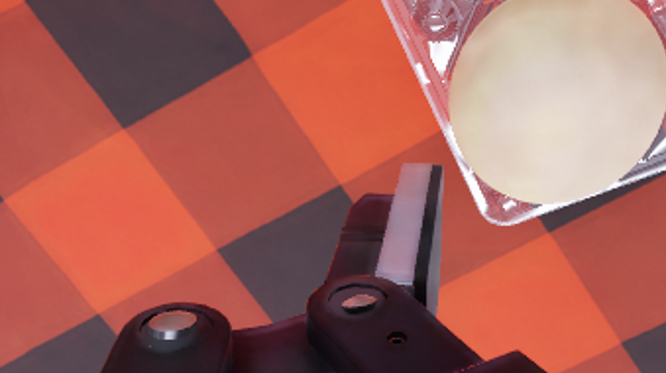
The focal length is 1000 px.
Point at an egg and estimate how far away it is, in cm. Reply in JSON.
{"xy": [537, 130], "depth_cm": 18.3}
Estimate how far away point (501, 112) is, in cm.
18.6
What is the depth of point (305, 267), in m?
0.274
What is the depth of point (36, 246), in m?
0.273
